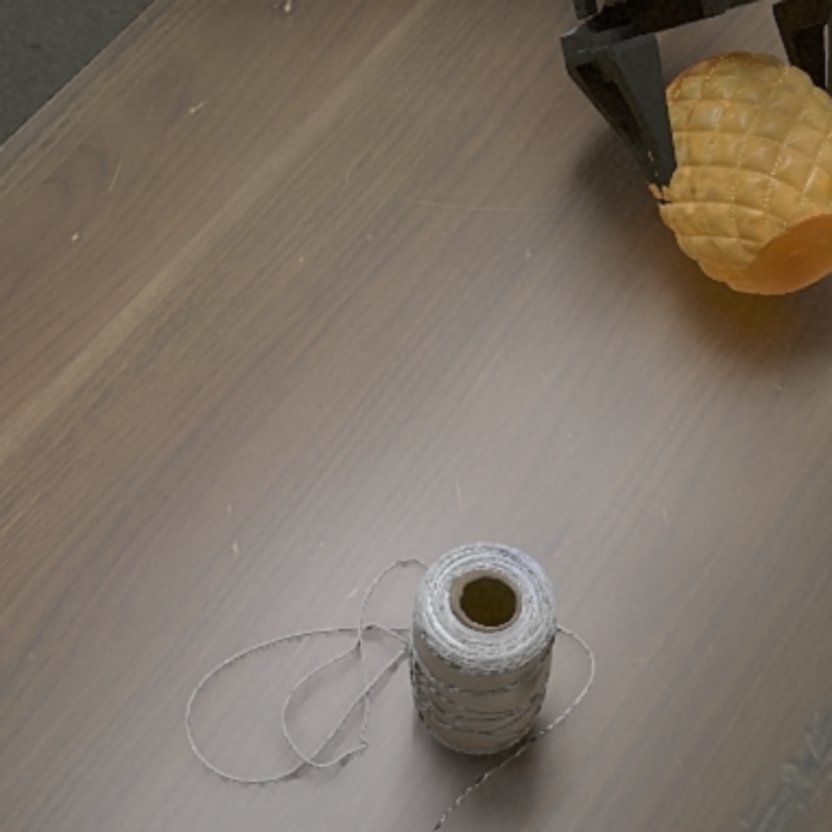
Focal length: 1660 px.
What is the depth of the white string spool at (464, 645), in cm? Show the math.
Real span ≈ 5.3 cm
Edges: (408, 637), (552, 658)
Span in pixels = √((552 − 408)² + (658 − 637)²) = 146 px
Depth = focal length × real span ÷ span in pixels = 1660 × 5.3 ÷ 146 = 60.3 cm
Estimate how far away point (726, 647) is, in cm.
67.8
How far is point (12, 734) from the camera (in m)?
0.658
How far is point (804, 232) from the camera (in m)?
0.680
